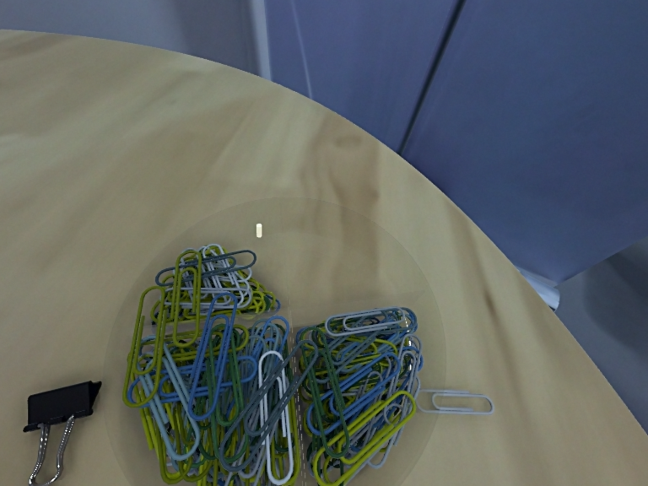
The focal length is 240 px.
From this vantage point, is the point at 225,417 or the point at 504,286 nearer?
the point at 225,417

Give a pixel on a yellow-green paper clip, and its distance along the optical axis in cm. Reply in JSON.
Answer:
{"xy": [353, 423], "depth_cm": 6.5}

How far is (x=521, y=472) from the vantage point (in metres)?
0.075

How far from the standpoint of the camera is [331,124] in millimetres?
191

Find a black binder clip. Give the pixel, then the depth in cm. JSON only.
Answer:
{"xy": [63, 405], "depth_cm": 7.1}

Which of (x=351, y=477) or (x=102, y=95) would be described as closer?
(x=351, y=477)

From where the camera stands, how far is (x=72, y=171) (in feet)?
0.443

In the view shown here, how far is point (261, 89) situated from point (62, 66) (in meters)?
0.173

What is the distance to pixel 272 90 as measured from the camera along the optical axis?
8.53 inches

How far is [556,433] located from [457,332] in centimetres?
4.1

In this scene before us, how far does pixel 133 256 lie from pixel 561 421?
18.2 cm

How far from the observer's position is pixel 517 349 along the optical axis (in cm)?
9.8

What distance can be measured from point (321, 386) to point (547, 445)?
7.9cm

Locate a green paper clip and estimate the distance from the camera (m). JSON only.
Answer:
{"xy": [218, 415], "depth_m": 0.059}

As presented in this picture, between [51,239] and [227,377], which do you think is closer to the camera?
[227,377]

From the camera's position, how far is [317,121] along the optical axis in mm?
192

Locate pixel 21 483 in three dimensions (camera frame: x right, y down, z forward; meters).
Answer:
(-0.083, 0.066, 0.065)

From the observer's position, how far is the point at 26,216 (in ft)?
0.377

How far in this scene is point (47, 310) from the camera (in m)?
0.091

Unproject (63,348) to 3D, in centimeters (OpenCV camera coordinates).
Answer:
(-9.2, 3.8, 8.4)
